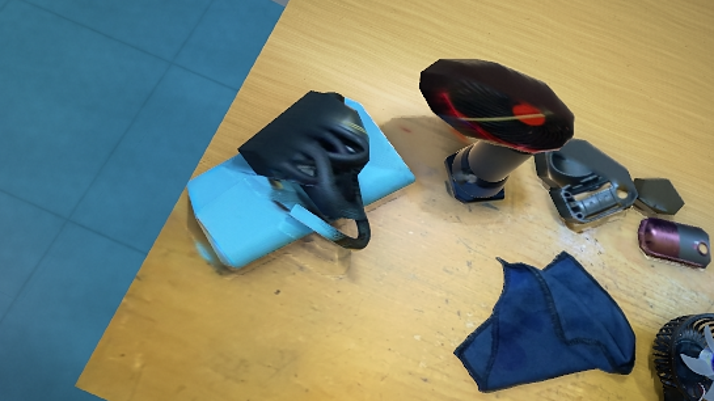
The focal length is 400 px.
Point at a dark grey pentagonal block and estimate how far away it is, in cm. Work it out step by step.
Position in the image: (657, 197)
Edges: (638, 195), (679, 195)
Apparent span = 679 - 638 = 41 px
True span ≈ 3.9 cm
Distance = focal length × true span / apparent span = 400 × 3.9 / 41 = 38.0 cm
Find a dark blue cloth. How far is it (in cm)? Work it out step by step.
Position in the image: (570, 308)
Edges: (534, 266), (549, 379)
Apparent span = √((549 - 534)² + (379 - 266)²) = 114 px
True span ≈ 9.0 cm
Distance = focal length × true span / apparent span = 400 × 9.0 / 114 = 31.6 cm
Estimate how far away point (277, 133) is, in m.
0.31
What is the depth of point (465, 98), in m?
0.27
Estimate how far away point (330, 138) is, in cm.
30.6
